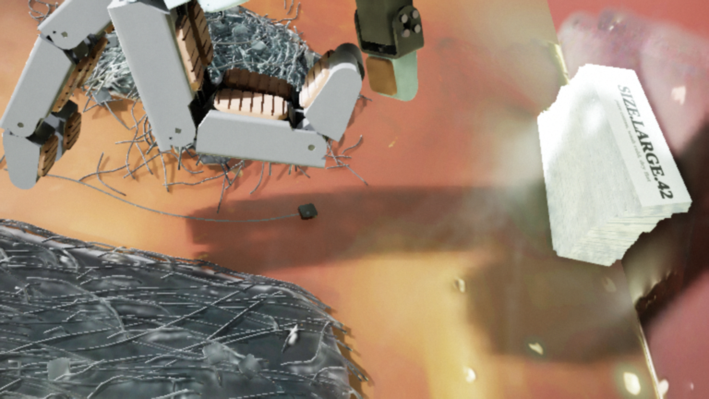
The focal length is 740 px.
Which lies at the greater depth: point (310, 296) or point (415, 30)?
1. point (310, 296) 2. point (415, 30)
1.
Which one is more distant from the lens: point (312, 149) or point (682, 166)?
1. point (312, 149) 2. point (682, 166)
2.
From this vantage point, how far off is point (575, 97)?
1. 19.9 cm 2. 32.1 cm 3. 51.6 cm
3.
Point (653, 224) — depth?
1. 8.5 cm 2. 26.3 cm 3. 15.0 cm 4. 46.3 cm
4.
